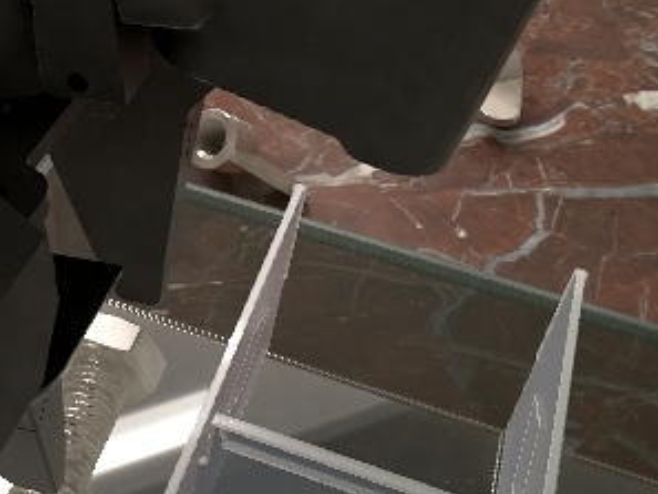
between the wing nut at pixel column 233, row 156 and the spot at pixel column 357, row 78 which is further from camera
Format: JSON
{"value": "wing nut at pixel column 233, row 156"}
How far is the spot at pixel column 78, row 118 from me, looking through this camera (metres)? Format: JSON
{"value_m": 0.227}
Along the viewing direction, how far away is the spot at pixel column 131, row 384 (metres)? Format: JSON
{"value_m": 0.253}
